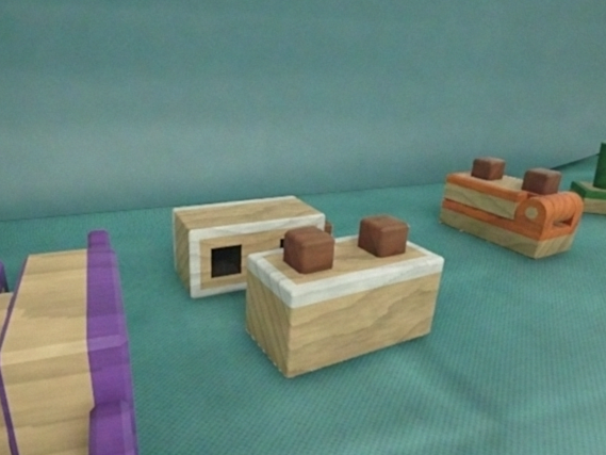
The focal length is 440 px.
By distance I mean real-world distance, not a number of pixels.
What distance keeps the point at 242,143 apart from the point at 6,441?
28.6cm

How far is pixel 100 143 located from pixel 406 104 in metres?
0.246

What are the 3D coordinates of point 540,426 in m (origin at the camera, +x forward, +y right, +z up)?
(0.138, 0.066, -0.057)

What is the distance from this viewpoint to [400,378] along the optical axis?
151 millimetres

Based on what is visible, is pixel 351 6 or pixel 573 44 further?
pixel 573 44

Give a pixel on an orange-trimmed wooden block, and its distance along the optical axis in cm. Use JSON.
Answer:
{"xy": [484, 209], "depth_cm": 27.2}

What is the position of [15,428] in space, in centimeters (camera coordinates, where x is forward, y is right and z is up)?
(5.1, -3.6, -2.5)

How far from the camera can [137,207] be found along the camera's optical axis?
289mm

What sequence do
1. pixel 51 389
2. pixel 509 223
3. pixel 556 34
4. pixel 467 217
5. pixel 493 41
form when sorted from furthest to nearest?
pixel 556 34
pixel 493 41
pixel 467 217
pixel 509 223
pixel 51 389

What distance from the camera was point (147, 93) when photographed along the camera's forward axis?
29.4cm

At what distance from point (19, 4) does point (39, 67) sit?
3.7 centimetres

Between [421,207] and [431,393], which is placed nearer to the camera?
[431,393]

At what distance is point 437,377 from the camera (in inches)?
6.05

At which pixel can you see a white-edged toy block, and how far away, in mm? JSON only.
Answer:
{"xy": [338, 309], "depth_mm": 145}

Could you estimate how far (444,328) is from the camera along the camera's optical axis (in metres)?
0.182

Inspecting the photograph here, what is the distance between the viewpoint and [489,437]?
0.131 meters

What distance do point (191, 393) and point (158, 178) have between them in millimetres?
194

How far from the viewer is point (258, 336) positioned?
0.158 m

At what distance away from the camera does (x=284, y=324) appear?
0.456 ft
